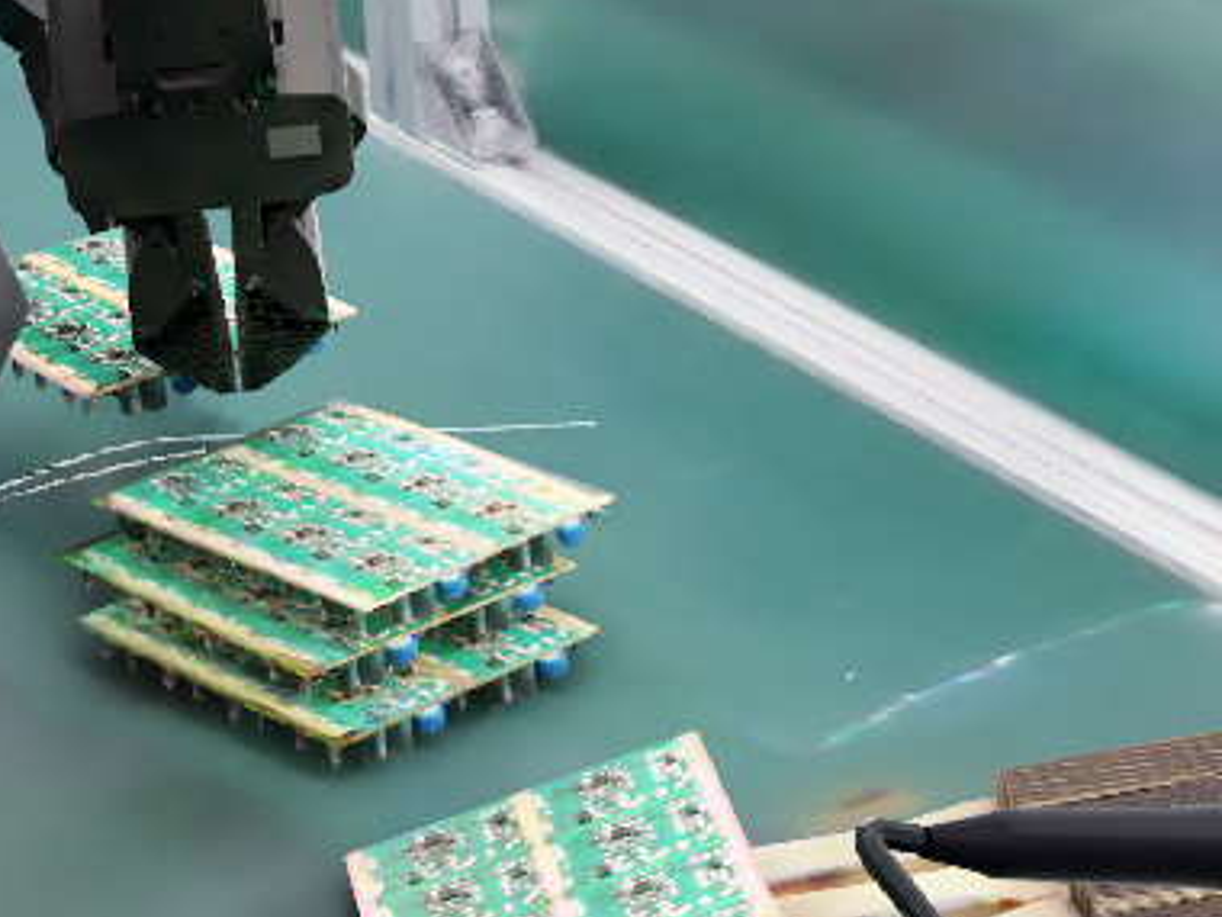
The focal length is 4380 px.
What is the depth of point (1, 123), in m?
1.75
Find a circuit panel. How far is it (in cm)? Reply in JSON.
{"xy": [323, 481], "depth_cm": 128.9}
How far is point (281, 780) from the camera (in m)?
1.21
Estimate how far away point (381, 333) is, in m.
1.51
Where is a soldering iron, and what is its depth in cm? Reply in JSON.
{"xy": [1165, 838], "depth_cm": 78.1}
